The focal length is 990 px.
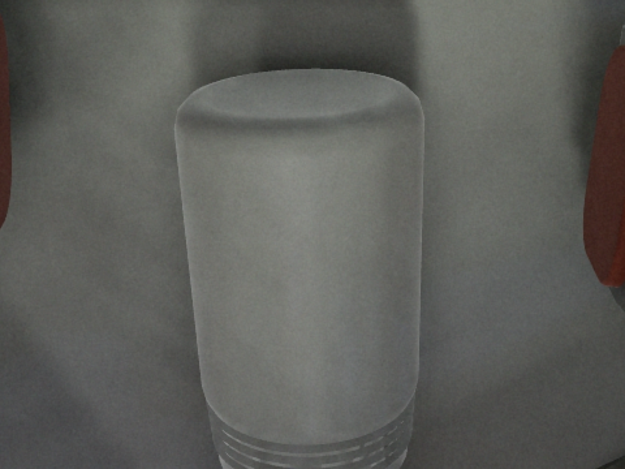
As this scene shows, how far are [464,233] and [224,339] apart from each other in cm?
5.6

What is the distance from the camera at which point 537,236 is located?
0.192 m

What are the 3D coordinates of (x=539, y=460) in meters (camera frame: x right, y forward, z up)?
(0.048, 0.211, -0.048)

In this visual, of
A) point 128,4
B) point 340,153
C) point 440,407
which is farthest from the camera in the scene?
point 440,407

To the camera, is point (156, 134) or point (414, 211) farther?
point (156, 134)

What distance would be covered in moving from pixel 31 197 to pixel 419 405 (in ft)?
0.294

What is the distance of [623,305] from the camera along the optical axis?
0.144 meters

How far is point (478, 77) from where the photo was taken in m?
0.181

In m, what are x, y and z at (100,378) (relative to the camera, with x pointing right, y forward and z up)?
(-0.044, 0.205, -0.030)

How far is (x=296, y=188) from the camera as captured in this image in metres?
0.145

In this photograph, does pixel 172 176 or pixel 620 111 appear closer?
pixel 620 111

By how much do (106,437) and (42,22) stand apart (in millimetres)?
88

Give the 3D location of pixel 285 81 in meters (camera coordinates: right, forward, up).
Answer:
(-0.005, 0.171, 0.027)

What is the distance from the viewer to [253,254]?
151 millimetres

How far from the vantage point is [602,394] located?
205 millimetres

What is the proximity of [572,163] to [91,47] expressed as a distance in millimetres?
92

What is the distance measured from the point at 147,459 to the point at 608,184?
0.116 meters

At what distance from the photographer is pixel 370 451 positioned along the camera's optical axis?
0.168 metres

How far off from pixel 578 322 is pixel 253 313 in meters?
0.077

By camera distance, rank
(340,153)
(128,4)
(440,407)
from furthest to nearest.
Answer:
(440,407) > (128,4) > (340,153)

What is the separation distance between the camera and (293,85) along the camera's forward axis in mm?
168

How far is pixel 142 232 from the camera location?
192mm

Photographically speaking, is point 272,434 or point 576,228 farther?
point 576,228
